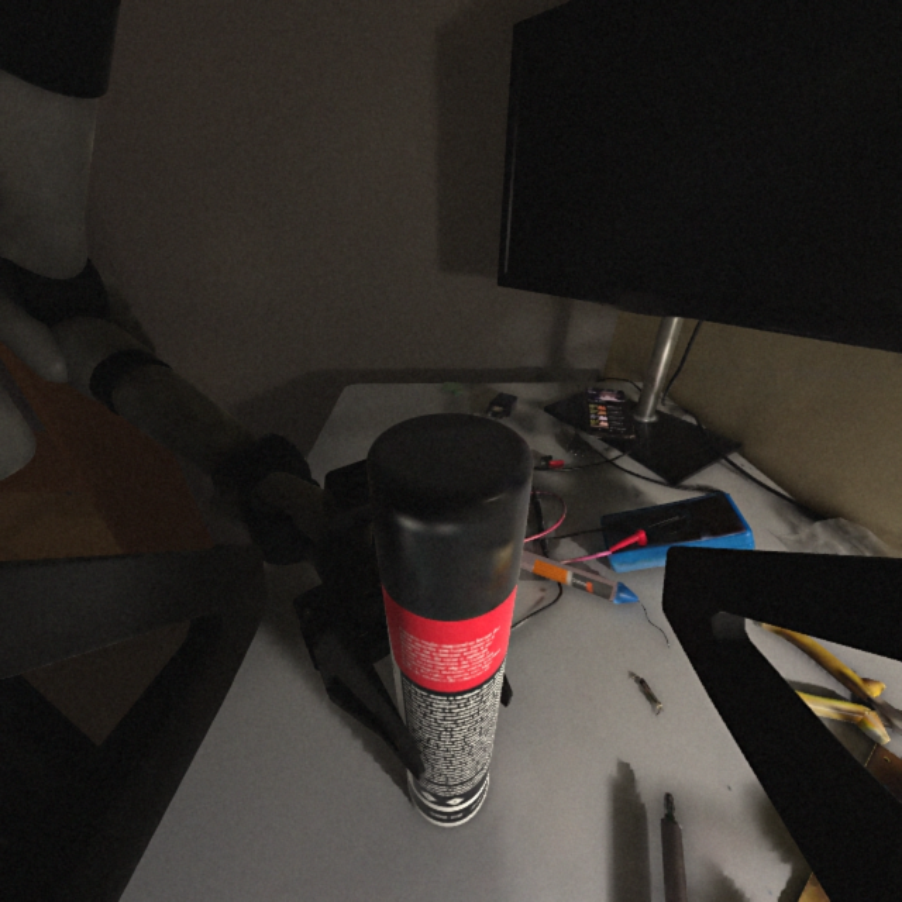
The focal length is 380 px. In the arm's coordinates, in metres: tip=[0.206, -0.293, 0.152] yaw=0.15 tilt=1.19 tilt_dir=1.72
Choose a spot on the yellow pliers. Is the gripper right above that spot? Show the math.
Yellow pliers: at (882, 709)
Where the gripper would land: (454, 884)
Offset right in the image ~ 0.311 m
Offset up in the image ~ 0.084 m
Image right, in the arm's axes = (cos(yaw), sin(yaw)) = (cos(0.15), sin(0.15)) = (0.989, 0.149)
Image up, in the arm's axes = (-sin(yaw), cos(yaw)) = (-0.149, 0.989)
Move = offset right * image right + offset up * image up = 0.311 * (0.989, 0.149) + 0.084 * (-0.149, 0.989) = (0.295, 0.129) m
New position = tip + move = (0.206, -0.293) + (0.295, 0.129) = (0.501, -0.164) m
Length of the move = sqrt(0.295**2 + 0.129**2) = 0.322 m
Lined up (within 0.02 m)? 0.322 >= 0.02, so no
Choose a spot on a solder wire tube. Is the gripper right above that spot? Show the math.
Solder wire tube: at (584, 578)
Where the gripper would land: (454, 884)
Offset right in the image ~ 0.124 m
Offset up in the image ~ 0.193 m
Image right, in the arm's axes = (cos(yaw), sin(yaw)) = (cos(0.15), sin(0.15)) = (0.989, 0.149)
Image up, in the arm's axes = (-sin(yaw), cos(yaw)) = (-0.149, 0.989)
Move = offset right * image right + offset up * image up = 0.124 * (0.989, 0.149) + 0.193 * (-0.149, 0.989) = (0.094, 0.209) m
New position = tip + move = (0.206, -0.293) + (0.094, 0.209) = (0.300, -0.084) m
Length of the move = sqrt(0.094**2 + 0.209**2) = 0.229 m
Lined up (within 0.02 m)? 0.229 >= 0.02, so no
